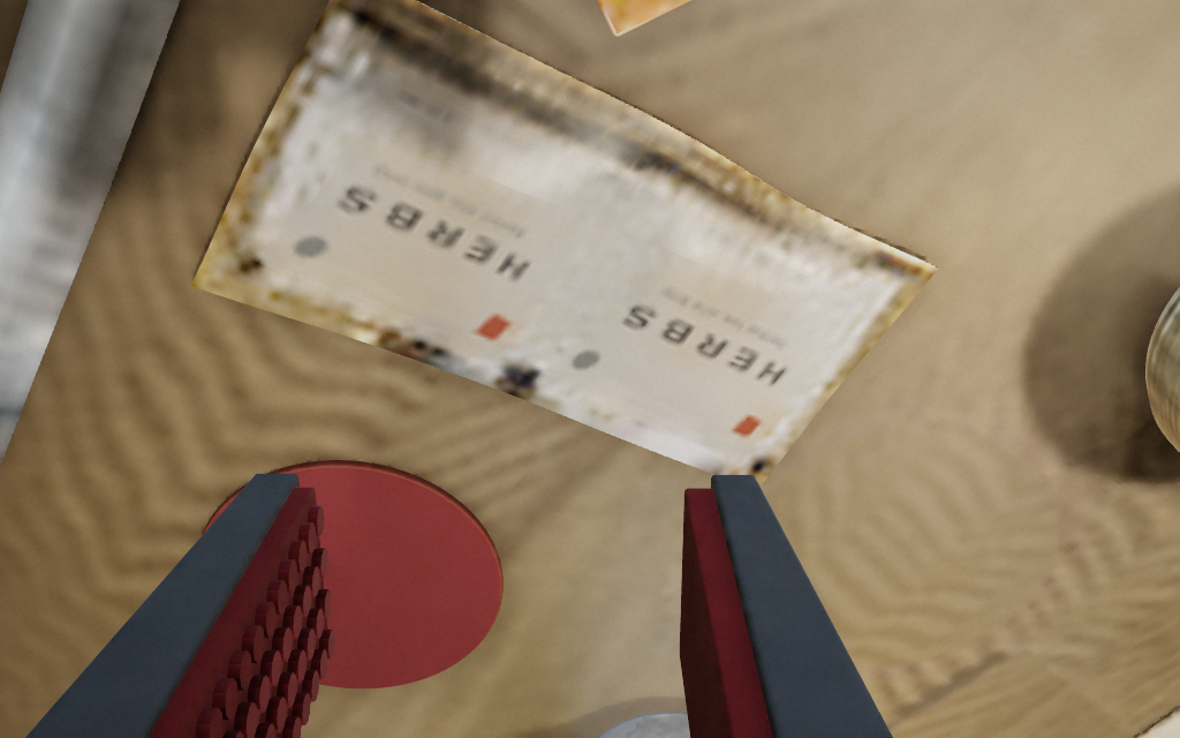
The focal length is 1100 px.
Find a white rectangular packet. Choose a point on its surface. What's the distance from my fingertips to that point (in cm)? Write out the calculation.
Where the fingertips would meet: pixel (506, 576), depth ≈ 12.2 cm
White rectangular packet: pixel (577, 288), depth ≈ 26.9 cm
Forward = object depth − fingertip depth = 26.9 − 12.2 = 14.7 cm
Right of the fingertips ≈ 0.6 cm
Down from the fingertips ≈ -4.2 cm
Straight-line distance = √(forward² + right² + down²) = √(14.7² + 0.6² + (-4.2)²) = 15.3 cm
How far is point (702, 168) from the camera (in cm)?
25.6
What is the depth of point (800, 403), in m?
0.293
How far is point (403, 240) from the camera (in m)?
0.255
